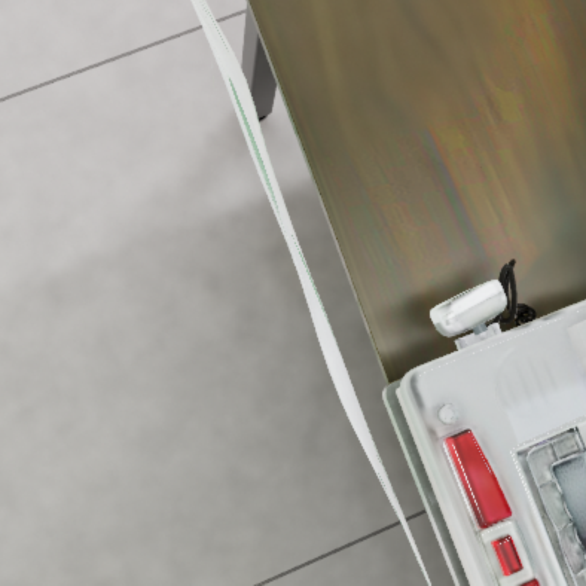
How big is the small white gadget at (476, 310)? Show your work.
Actual size ~ 4.7 cm
Endpoints: (437, 330), (505, 296)
Size in pixels = sqrt((505 - 437)**2 + (330 - 296)**2) = 76 px
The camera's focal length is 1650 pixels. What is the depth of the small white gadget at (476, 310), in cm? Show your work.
Depth = focal length * actual size / size in pixels = 1650 * 4.7 / 76 = 102.0 cm
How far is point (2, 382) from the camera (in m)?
1.777
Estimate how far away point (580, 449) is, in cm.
98.9
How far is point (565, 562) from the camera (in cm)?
96.2
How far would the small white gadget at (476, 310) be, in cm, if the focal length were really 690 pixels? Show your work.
Depth = focal length * actual size / size in pixels = 690 * 4.7 / 76 = 42.7 cm
